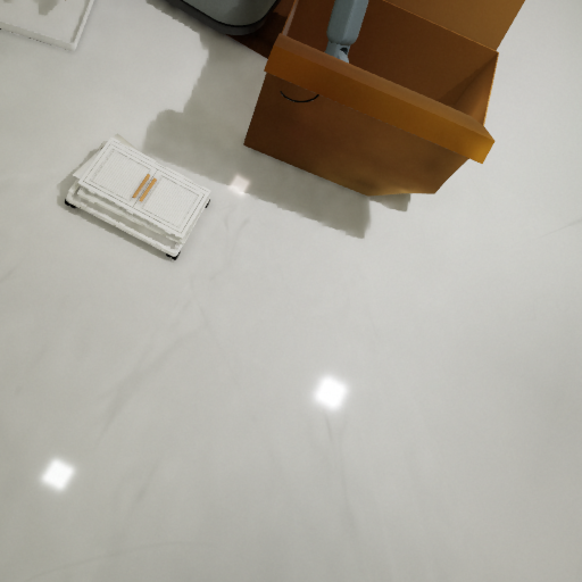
Tell me the distance between the camera and the surface at (x=299, y=0).
2.12 meters
Distance of the white door panel seen at (x=127, y=179) from the lens?
1.96 meters
In this picture, how far from the camera is the stacked panel seen at (x=86, y=196)?
1.93 meters
depth of the surface at (x=343, y=81)
1.71 meters
Report the depth value at the surface at (x=79, y=31).
2.18 meters
Which sits in front relative to the camera, the surface at (x=263, y=25) or the surface at (x=490, y=53)?
The surface at (x=490, y=53)
